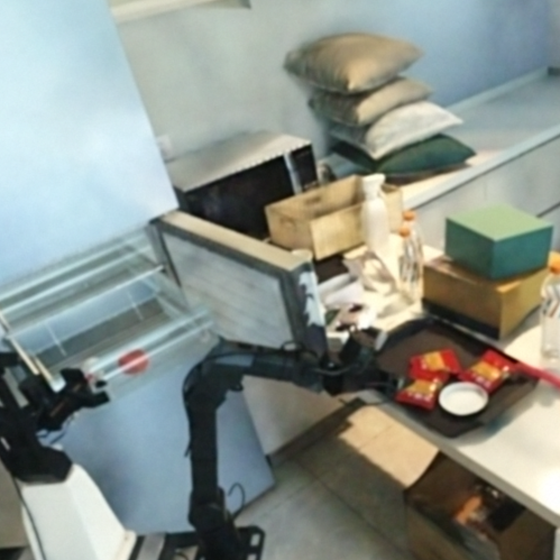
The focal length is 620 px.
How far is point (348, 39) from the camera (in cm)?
230.0
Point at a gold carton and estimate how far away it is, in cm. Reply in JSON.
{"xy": [521, 296], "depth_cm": 154.3}
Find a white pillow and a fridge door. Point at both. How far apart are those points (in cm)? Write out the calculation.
White pillow: at (424, 126), depth ≈ 238.8 cm
Fridge door: at (34, 79), depth ≈ 136.8 cm
Offset in the image plane ≈ 100.8 cm
Depth offset = 238.8 - 136.8 = 102.0 cm
Total distance = √(offset in the image plane² + depth offset²) = √(100.8² + 102.0²) = 143.4 cm
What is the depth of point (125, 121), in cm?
152.7
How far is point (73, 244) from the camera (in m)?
1.56
